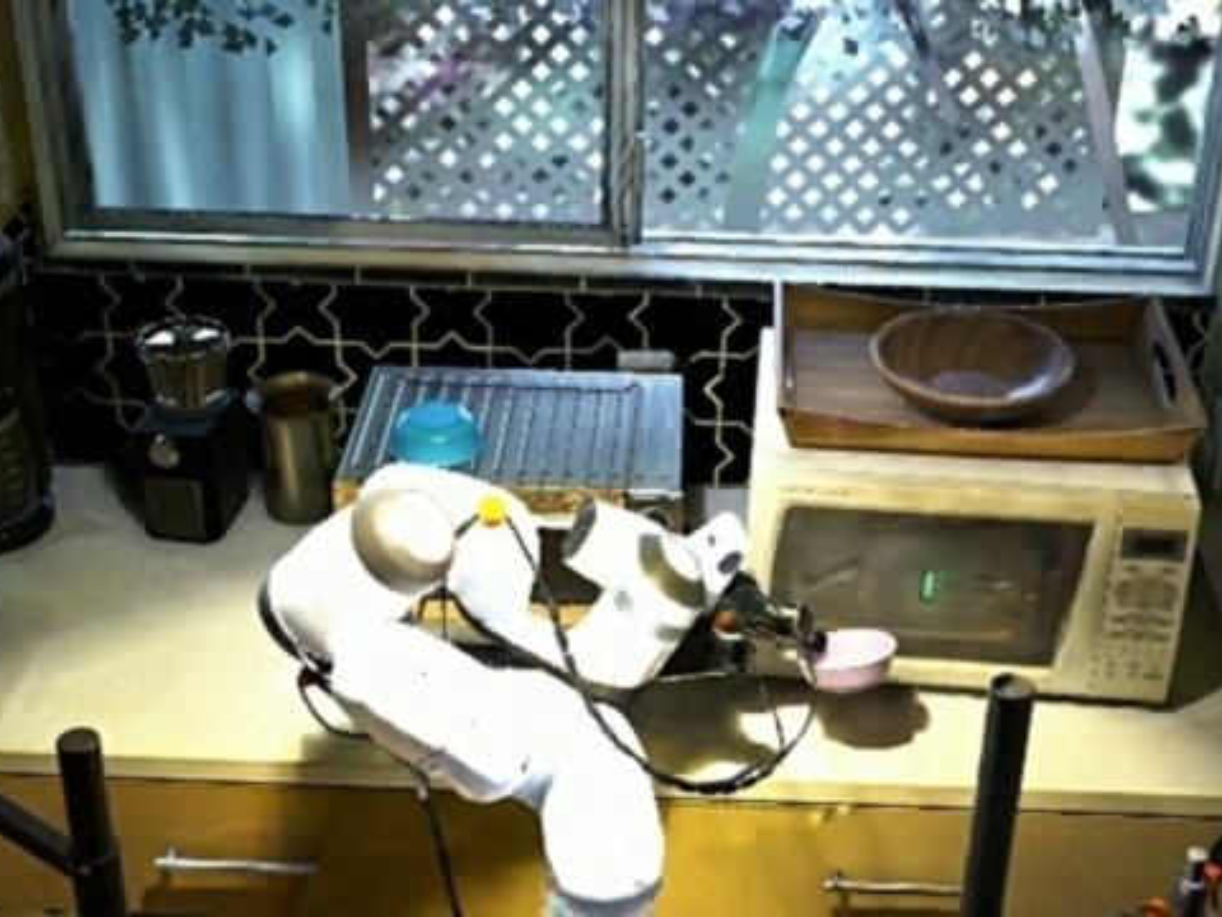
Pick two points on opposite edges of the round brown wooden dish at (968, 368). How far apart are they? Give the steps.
Real span: about 24.9 cm
Edge pixels: (873, 364), (1074, 364)
Apparent span = 1074 - 873 = 201 px
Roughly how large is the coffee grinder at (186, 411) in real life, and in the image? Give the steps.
Real span: about 30.9 cm
Edge pixels: (177, 318), (199, 544)
Apparent span = sqrt((199 - 177)^2 + (544 - 318)^2) = 227 px
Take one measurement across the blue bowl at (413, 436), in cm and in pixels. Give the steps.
Real span: about 10.6 cm
Edge pixels: (392, 433), (480, 433)
Apparent span = 480 - 392 = 88 px
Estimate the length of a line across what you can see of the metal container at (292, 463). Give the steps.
Real span: about 21.2 cm
Edge pixels: (292, 371), (292, 524)
Apparent span = 524 - 371 = 153 px
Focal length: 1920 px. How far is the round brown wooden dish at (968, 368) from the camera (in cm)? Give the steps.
Distance = focal length * real span / apparent span = 1920 * 24.9 / 201 = 237.9 cm
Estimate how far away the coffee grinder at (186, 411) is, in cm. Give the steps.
Distance = focal length * real span / apparent span = 1920 * 30.9 / 227 = 261.4 cm
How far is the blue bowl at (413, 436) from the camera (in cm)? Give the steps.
Distance = focal length * real span / apparent span = 1920 * 10.6 / 88 = 231.3 cm
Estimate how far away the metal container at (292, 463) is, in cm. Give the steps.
Distance = focal length * real span / apparent span = 1920 * 21.2 / 153 = 266.0 cm
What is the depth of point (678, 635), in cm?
201.8
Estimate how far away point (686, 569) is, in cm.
202.1
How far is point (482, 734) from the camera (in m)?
1.717
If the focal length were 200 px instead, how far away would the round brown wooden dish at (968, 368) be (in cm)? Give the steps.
Distance = focal length * real span / apparent span = 200 * 24.9 / 201 = 24.8 cm
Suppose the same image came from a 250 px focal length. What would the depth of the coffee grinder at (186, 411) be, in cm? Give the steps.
Distance = focal length * real span / apparent span = 250 * 30.9 / 227 = 34.0 cm
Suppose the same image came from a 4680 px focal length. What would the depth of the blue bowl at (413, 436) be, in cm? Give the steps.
Distance = focal length * real span / apparent span = 4680 * 10.6 / 88 = 563.7 cm
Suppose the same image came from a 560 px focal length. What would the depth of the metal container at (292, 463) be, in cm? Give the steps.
Distance = focal length * real span / apparent span = 560 * 21.2 / 153 = 77.6 cm
